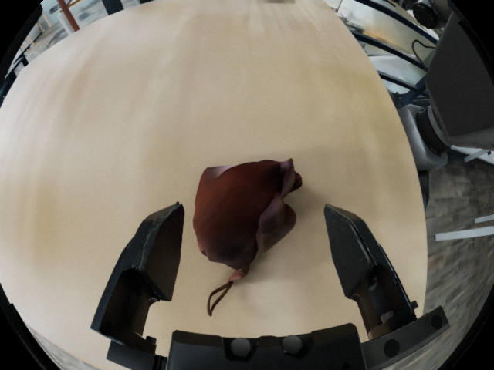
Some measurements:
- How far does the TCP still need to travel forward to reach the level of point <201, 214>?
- 1.1 centimeters
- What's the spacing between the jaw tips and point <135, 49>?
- 35.1 centimeters
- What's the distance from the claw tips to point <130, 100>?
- 22.9 centimeters
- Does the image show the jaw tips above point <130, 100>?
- no
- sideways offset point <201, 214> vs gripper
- 3.4 centimeters to the left
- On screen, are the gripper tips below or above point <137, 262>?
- above
